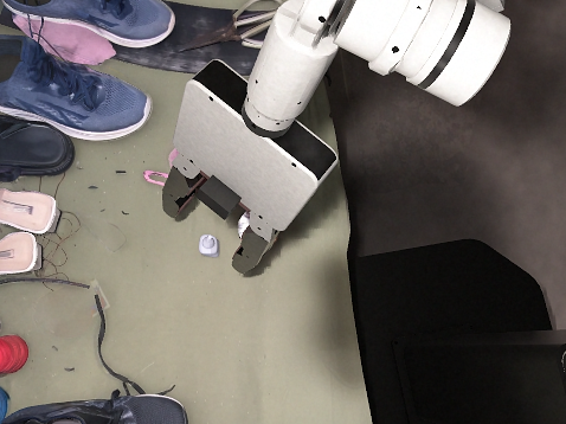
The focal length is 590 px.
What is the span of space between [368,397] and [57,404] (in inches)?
23.60

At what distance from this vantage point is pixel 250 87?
0.48 m

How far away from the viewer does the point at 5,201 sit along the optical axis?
0.82 meters

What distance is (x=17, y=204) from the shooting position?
81.4 centimetres

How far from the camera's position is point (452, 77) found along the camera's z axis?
382 mm

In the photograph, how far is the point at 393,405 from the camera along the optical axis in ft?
3.73

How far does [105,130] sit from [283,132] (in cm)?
45.2

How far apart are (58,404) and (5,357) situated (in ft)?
0.31

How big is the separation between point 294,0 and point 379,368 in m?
0.87

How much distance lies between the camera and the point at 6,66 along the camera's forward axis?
89.2cm

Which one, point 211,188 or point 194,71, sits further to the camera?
point 194,71

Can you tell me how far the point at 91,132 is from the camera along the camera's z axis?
88.7cm

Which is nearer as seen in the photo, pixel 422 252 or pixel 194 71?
pixel 194 71

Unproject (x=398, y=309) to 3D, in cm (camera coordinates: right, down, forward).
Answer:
(23.2, 19.7, 118.0)

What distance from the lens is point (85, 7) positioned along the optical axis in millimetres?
877

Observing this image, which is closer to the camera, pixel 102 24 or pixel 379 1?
pixel 379 1

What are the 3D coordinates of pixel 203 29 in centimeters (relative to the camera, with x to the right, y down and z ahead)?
(-13.4, -30.6, 98.6)
